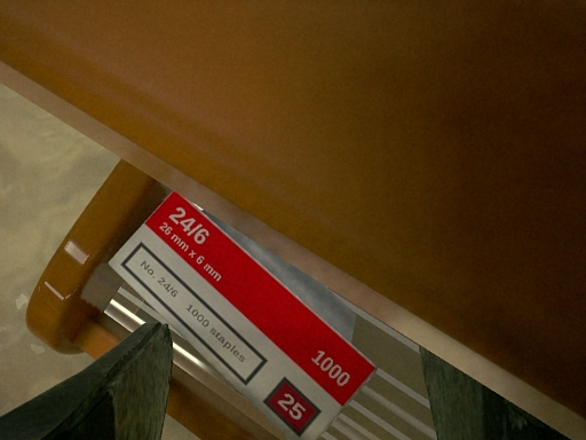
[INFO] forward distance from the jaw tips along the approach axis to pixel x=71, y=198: 7 cm
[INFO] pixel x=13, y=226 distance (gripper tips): 12 cm
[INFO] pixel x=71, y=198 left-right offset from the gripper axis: left: 7 cm
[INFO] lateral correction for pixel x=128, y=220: left
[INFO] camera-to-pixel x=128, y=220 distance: 16 cm
